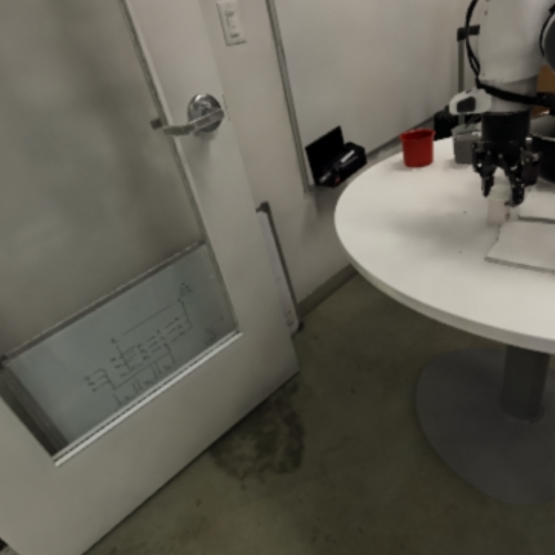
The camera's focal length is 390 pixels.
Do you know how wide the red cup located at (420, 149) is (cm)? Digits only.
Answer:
7.7
